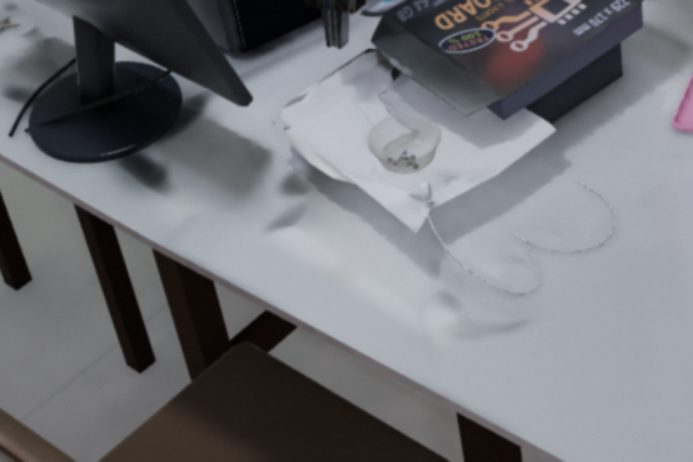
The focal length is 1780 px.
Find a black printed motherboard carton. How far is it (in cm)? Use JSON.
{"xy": [558, 11], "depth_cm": 237.7}
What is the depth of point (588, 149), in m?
2.325
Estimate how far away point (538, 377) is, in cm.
203.2
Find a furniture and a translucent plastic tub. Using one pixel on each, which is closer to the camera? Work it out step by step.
Furniture: at (115, 289), depth ≈ 307.7 cm
Translucent plastic tub: at (407, 129), depth ≈ 230.7 cm
Comparison: 230.7 < 307.7
Closer to the camera: translucent plastic tub
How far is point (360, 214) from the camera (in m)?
2.285
